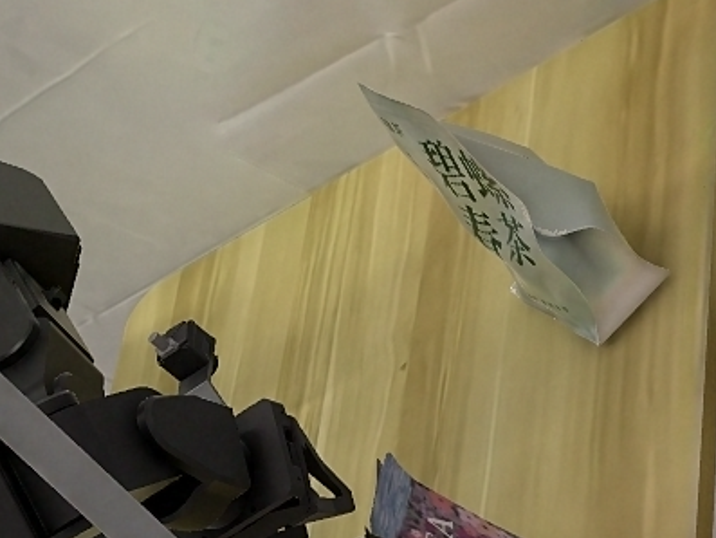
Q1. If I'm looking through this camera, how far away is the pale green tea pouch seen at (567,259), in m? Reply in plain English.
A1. The camera is 2.67 metres from the pale green tea pouch seen at (567,259).

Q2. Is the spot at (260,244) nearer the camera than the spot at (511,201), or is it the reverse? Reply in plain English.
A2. It's the spot at (511,201).

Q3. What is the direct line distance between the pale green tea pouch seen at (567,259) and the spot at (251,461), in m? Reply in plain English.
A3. roughly 0.44 metres

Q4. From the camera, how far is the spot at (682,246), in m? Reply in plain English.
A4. It's roughly 2.71 metres from the lens.

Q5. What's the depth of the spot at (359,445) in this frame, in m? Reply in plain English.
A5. Close to 2.82 metres.

